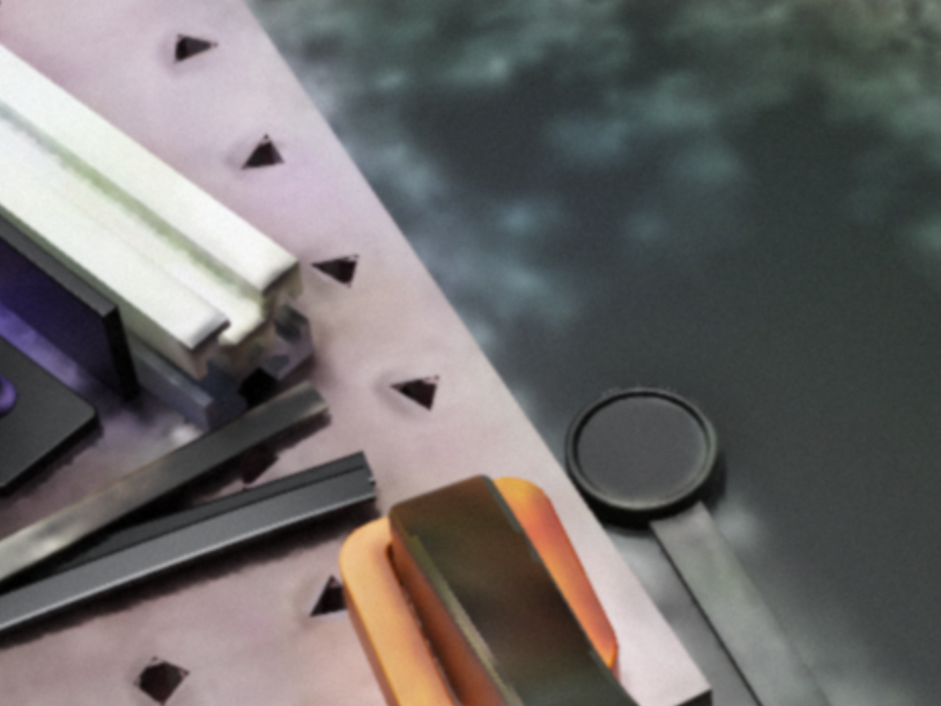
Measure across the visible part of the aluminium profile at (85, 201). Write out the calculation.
Real size ≈ 3.1 cm
Endpoints: (8, 309), (131, 138)
Apparent size = √((131 − 8)² + (309 − 138)²) = 211 px
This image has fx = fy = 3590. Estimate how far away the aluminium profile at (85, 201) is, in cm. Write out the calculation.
Distance from the camera = focal length × real size / apparent size = 3590 × 3.1 / 211 = 52.7 cm
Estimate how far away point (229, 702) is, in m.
0.465
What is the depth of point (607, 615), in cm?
46.8
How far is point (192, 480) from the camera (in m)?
0.484
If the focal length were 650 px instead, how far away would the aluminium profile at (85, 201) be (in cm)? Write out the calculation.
Distance from the camera = focal length × real size / apparent size = 650 × 3.1 / 211 = 9.5 cm
